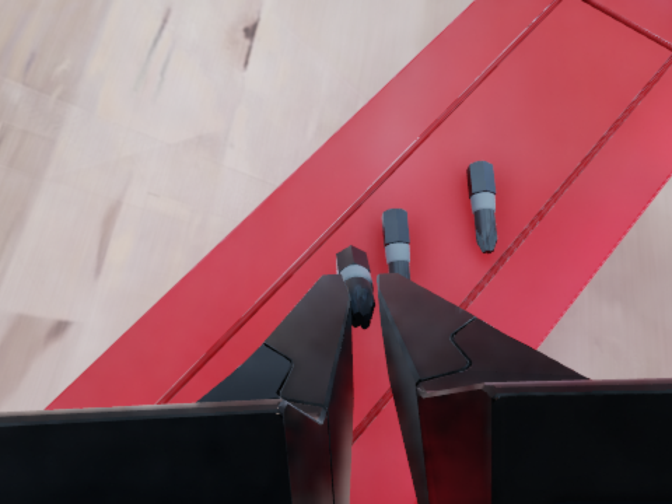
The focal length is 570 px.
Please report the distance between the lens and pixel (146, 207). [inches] 10.7 in
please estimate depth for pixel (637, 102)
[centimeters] 16.9 cm
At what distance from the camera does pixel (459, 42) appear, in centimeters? 17.8 cm
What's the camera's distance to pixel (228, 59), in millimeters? 306 mm
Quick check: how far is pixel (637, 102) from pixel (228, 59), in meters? 0.209 m
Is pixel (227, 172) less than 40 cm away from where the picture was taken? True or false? true
